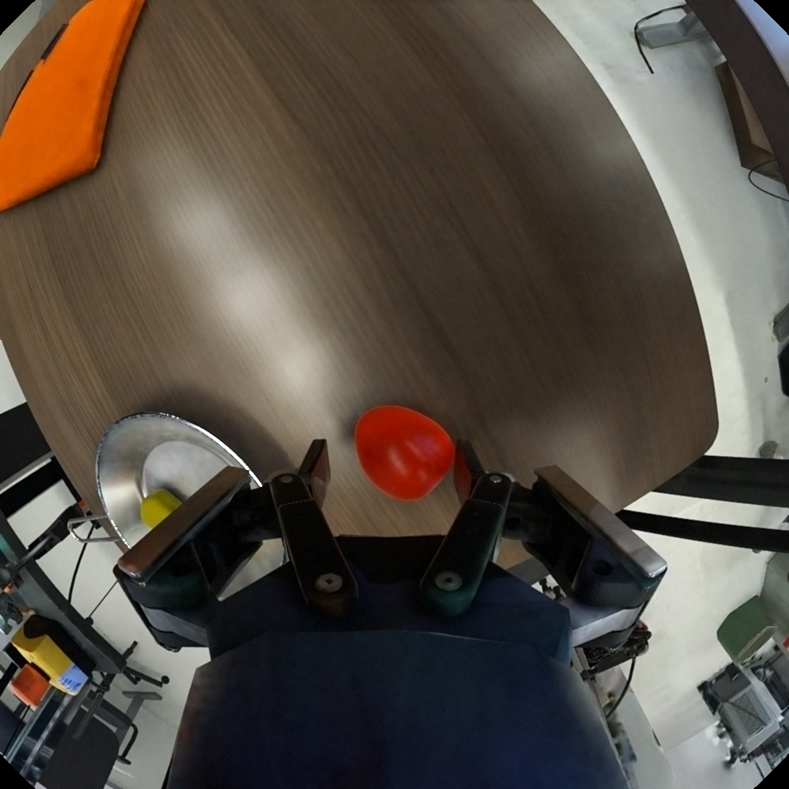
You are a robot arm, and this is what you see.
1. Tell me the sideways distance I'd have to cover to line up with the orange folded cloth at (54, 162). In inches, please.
The horizontal offset in the image from the tool tip to the orange folded cloth at (54, 162) is 8.6 inches left.
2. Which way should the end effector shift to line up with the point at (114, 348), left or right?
From the hand's current position, the point at (114, 348) is to the left.
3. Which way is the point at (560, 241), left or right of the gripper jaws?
To reach the point at (560, 241), the hand has to go right.
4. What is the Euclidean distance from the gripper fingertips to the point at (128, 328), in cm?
Straight-line range from the fingertips to the point at (128, 328): 16.9 centimeters.
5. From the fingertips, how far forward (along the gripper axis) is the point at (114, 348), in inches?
The approach depth from the fingertips to the point at (114, 348) is about 0.8 inches.
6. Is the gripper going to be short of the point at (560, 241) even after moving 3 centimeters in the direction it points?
no
